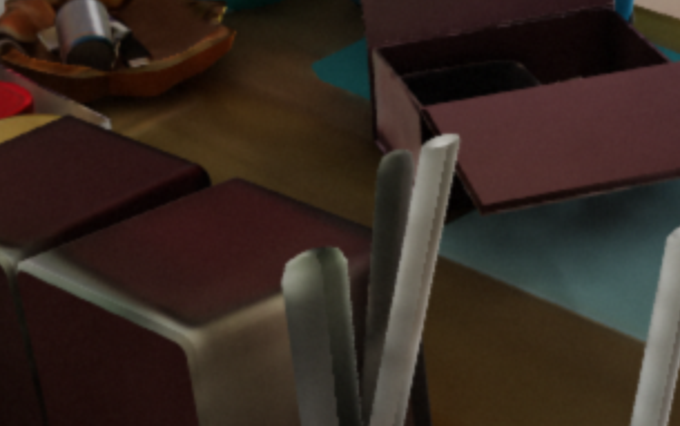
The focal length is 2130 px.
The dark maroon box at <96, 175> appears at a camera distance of 845 millimeters.
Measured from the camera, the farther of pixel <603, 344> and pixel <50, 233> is pixel <603, 344>.
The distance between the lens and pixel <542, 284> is 1047 millimeters.
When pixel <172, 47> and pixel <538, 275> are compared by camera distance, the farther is pixel <172, 47>.
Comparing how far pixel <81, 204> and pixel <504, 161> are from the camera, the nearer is pixel <81, 204>.
